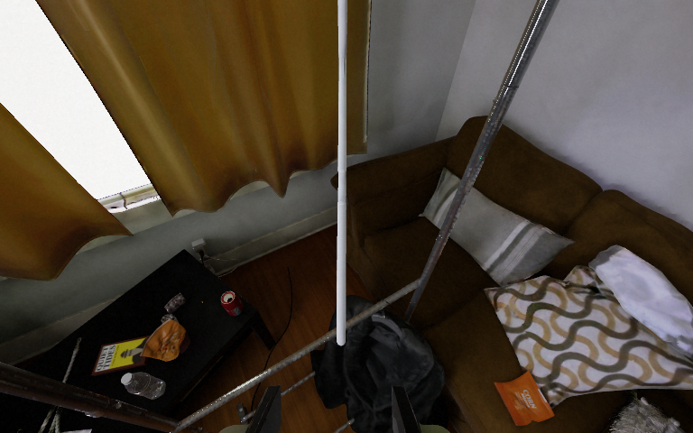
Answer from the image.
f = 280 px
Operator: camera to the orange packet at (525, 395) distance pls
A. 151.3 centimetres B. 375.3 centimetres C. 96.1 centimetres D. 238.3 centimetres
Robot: C
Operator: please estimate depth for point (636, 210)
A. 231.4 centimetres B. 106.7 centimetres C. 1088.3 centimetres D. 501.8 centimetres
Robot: B
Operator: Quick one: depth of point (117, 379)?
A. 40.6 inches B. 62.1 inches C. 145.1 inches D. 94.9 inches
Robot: A
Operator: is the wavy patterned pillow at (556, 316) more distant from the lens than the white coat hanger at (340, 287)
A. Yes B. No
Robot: A
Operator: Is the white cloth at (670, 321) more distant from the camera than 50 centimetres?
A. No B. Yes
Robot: B
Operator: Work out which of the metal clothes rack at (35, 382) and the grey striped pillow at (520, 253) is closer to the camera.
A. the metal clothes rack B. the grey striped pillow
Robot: A
